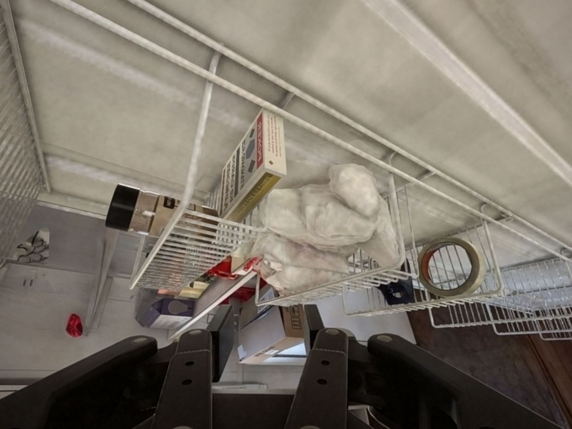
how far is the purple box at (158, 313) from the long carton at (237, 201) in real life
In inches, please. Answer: about 43.6 inches
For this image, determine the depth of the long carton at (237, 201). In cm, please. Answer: about 21.5 centimeters
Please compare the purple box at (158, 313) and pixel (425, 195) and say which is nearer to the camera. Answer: pixel (425, 195)
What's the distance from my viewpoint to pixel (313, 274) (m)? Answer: about 0.371 meters
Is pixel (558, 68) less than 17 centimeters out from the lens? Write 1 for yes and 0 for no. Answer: 0
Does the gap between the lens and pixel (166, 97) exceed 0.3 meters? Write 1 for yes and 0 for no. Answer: 0
